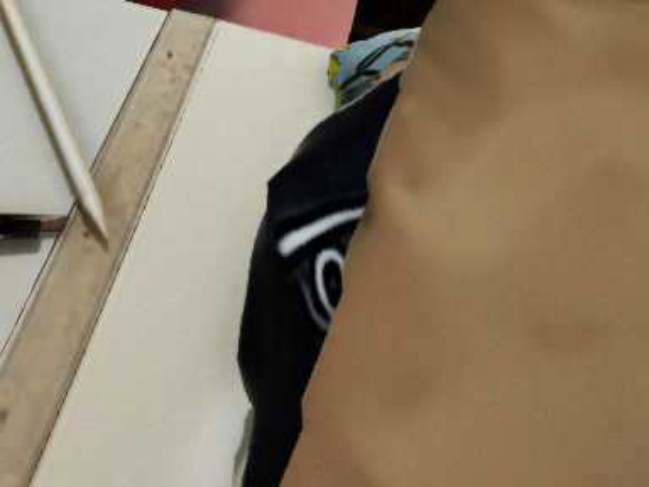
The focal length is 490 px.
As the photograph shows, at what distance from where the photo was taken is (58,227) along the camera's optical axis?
0.474 ft

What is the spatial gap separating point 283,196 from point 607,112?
0.186ft

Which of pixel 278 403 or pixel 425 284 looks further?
pixel 278 403

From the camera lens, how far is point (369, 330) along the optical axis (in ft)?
0.198

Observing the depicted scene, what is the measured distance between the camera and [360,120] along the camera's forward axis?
10.0cm

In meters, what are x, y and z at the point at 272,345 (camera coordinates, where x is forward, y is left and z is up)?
(0.099, 0.010, -0.021)

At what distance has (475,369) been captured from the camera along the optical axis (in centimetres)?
5.7

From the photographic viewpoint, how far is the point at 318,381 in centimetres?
6.1

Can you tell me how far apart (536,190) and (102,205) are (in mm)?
126

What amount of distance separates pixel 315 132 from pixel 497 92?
50 millimetres

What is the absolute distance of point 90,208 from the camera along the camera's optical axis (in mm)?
144

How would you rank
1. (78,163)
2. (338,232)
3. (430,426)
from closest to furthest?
1. (430,426)
2. (338,232)
3. (78,163)

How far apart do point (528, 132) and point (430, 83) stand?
0.015 m

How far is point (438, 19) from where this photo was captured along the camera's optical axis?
0.228ft

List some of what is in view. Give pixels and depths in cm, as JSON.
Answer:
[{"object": "tweezers", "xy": [4, 224], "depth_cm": 14.1}, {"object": "wooden stick", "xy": [16, 24], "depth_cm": 16.8}]

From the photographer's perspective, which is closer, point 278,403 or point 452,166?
point 452,166

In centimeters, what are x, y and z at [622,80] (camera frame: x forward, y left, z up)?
(6.4, -4.1, 2.2)

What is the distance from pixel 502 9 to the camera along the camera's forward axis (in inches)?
2.71
